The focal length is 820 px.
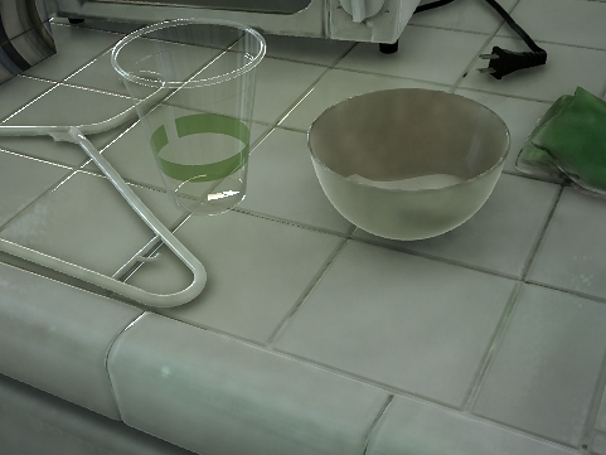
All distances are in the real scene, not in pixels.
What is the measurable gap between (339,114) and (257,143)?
0.103m

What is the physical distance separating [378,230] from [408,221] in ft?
0.077

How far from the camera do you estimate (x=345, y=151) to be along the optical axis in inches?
22.23

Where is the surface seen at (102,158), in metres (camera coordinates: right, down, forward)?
(-0.151, -0.052, 0.614)

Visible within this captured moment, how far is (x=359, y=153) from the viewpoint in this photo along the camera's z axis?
57.1 centimetres

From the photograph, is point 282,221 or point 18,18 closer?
point 282,221

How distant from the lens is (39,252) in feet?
1.718

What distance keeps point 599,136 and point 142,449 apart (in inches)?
14.58

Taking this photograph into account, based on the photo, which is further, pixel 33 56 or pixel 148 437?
pixel 33 56

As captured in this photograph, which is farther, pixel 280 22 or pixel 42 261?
pixel 280 22

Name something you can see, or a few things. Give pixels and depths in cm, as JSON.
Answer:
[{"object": "plastic clothes hanger", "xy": [69, 269], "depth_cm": 50.9}, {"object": "beige bowl", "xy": [408, 144], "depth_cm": 57.7}, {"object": "green cloth", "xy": [572, 126], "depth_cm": 59.2}, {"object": "clear plastic cup", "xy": [214, 64], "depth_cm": 56.1}]

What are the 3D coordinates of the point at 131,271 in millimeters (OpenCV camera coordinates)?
(-109, 28, 517)

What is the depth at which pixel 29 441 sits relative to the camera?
0.529 metres

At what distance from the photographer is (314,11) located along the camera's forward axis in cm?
72.1

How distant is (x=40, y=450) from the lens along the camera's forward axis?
0.529 meters

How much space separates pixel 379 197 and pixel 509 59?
28.3 cm

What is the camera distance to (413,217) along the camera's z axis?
0.481 metres

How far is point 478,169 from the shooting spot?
0.545m
